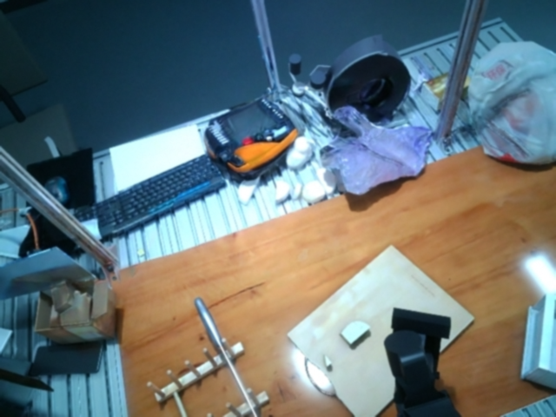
How far away does the wooden dish rack at (241, 411) sit from the point where this was shot? -> about 35.5 inches
Please give distance of the surface at (21, 130) from the wooden dish rack at (241, 411). -> about 64.2 inches
how far away is the surface at (467, 139) from the white paper sheet at (153, 154) -> about 36.0 inches
distance from camera to the purple plastic bag at (360, 152)? -> about 42.0 inches
